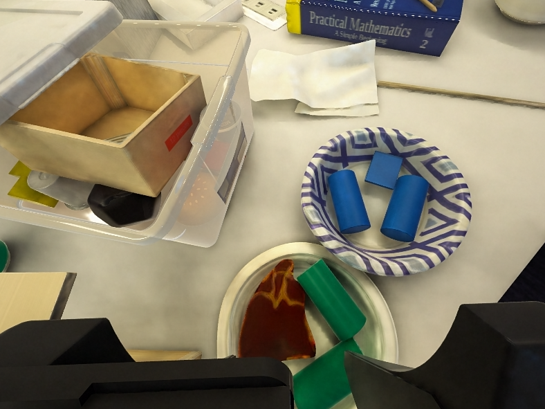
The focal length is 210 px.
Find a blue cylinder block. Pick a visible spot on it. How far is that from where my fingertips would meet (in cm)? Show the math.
Where the fingertips would meet: pixel (290, 358), depth ~ 13.2 cm
Blue cylinder block: pixel (354, 214), depth ~ 19.1 cm
Forward = object depth - fingertip depth = 19.1 - 13.2 = 5.9 cm
Right of the fingertips ~ 6.0 cm
Down from the fingertips ~ -8.9 cm
Total distance = sqrt(forward**2 + right**2 + down**2) = sqrt(5.9**2 + 6.0**2 + (-8.9)**2) = 12.2 cm
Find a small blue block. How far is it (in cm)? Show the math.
Pixel: (385, 172)
Edges: (369, 165), (398, 174)
Apparent span = sqrt((398 - 369)**2 + (174 - 165)**2) = 30 px
Real span ~ 3.1 cm
Depth = focal length * real span / apparent span = 210 * 3.1 / 30 = 21.7 cm
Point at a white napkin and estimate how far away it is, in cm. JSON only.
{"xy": [348, 90], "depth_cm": 28.2}
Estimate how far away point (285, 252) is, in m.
0.20
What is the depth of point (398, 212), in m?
0.19
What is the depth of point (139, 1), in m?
0.34
